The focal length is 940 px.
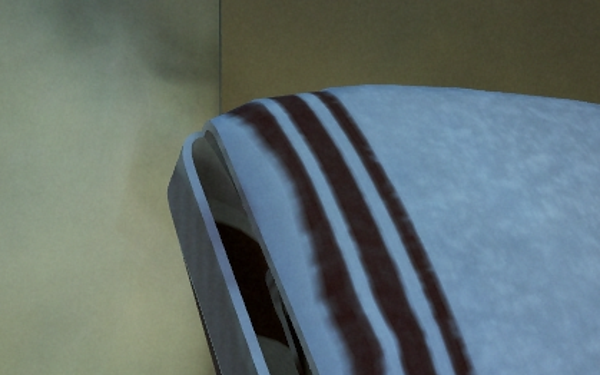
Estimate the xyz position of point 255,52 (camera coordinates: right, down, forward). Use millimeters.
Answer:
(-33, -102, 708)

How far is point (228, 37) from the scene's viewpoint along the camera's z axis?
737 millimetres

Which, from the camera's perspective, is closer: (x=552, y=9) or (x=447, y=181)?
(x=447, y=181)

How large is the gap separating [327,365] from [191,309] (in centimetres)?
69.9

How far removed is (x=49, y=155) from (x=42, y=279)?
0.098 meters

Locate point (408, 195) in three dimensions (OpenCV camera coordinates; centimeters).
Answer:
(1.7, 0.1, 15.2)

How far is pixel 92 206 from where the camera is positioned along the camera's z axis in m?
0.737

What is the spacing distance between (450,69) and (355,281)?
427mm

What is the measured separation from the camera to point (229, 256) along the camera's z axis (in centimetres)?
17.4

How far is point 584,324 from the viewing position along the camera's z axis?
14.5cm

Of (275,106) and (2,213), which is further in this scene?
(2,213)

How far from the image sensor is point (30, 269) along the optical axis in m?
0.717

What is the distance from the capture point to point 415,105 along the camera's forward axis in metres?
0.173

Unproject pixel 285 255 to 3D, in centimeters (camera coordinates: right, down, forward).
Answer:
(-0.2, 1.0, 13.8)

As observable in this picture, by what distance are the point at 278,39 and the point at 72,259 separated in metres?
0.238

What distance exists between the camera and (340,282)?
134 millimetres

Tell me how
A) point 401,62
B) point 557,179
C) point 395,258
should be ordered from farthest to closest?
point 401,62 → point 557,179 → point 395,258

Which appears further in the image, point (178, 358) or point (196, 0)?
point (178, 358)

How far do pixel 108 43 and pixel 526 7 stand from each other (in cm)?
34.6

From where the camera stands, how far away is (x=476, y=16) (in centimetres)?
52.4

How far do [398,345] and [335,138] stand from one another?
4.2 centimetres

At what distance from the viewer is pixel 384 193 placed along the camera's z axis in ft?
0.496

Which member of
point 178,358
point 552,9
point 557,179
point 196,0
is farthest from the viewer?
point 178,358
